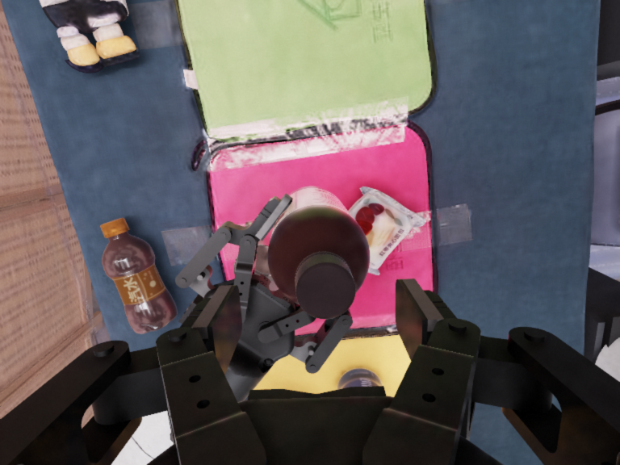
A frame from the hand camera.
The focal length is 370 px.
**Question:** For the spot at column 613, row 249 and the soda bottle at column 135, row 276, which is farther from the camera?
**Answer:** The spot at column 613, row 249

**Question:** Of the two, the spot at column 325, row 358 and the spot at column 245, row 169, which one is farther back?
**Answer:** The spot at column 245, row 169

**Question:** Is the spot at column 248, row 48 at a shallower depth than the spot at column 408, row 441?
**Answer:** No

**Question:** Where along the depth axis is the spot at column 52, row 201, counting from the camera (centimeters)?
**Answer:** 105.1 centimeters

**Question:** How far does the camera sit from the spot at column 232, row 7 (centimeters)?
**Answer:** 44.0 centimeters

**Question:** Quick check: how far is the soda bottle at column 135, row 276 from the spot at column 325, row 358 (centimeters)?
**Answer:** 30.0 centimeters

